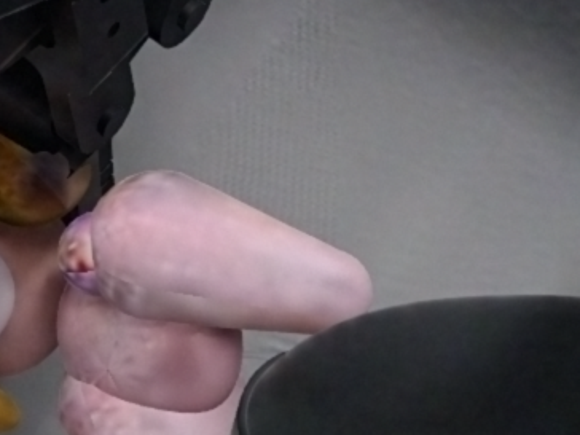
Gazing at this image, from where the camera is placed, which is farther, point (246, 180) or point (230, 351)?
point (246, 180)

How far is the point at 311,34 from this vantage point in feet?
1.750

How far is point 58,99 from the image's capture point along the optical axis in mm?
398

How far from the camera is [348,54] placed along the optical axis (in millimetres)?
532

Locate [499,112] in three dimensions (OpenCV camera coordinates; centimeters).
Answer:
(3.9, -1.9, 53.0)

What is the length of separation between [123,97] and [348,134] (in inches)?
4.78

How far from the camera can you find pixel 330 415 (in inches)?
12.66

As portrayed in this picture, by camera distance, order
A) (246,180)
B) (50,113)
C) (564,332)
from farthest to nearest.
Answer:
(246,180)
(50,113)
(564,332)

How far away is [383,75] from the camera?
0.531m

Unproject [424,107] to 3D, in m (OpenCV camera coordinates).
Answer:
(0.025, -0.020, 0.530)

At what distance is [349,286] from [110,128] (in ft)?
0.133

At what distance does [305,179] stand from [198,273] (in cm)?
12.2

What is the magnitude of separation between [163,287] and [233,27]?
13.7 cm

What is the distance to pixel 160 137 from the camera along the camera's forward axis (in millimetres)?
525

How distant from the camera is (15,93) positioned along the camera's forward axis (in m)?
0.410

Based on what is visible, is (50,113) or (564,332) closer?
(564,332)

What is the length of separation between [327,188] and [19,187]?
0.119 m

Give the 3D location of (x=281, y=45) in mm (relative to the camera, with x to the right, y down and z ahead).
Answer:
(-2, -32, 532)

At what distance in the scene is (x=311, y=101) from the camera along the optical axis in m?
0.529

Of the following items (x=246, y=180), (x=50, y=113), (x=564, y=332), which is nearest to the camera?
(x=564, y=332)

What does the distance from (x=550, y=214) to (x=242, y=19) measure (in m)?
0.067

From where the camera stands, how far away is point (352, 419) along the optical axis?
0.319 m
